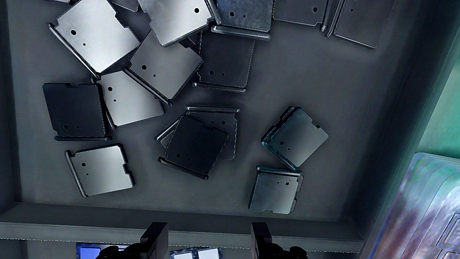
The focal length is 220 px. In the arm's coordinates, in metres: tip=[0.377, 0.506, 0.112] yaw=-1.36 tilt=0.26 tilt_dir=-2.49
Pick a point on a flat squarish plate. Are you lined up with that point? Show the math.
Flat squarish plate: pixel (76, 100)
Going straight down, the gripper lands at: (207, 180)
Gap right in the image ≈ -0.086 m
Gap up in the image ≈ 0.071 m
Image right, in the arm's axes = (cos(yaw), sin(yaw)) = (cos(-1.36), sin(-1.36)) = (0.209, -0.978)
Image up, in the arm's axes = (-sin(yaw), cos(yaw)) = (0.978, 0.209)
Move = gap right × image right + gap up × image up = -0.086 × (0.209, -0.978) + 0.071 × (0.978, 0.209) = (0.051, 0.099) m
Goal = tip + move = (0.377, 0.506) + (0.051, 0.099) = (0.428, 0.605) m
Distance to move = √(0.051² + 0.099²) = 0.111 m
Lined up (within 0.02 m)? 0.111 ≥ 0.02, so no
